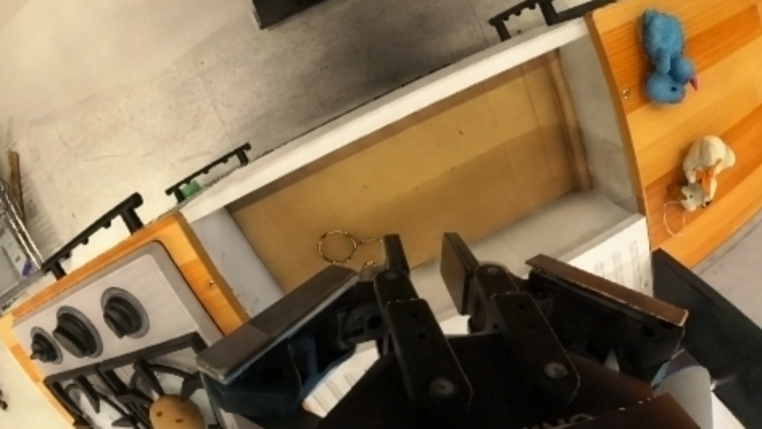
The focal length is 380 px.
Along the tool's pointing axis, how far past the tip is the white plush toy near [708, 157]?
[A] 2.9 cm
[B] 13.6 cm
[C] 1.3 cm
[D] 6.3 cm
A
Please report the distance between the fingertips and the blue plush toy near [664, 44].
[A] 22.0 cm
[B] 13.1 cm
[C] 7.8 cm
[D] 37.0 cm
A
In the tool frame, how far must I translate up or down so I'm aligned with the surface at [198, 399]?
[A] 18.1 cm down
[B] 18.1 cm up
A
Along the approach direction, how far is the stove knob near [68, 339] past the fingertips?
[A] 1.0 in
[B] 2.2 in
B
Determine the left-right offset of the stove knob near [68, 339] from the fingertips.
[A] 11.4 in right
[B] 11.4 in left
B
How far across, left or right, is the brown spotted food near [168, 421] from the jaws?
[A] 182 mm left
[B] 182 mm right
A
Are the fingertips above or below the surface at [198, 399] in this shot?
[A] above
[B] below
A
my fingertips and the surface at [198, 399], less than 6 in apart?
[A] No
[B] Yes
A
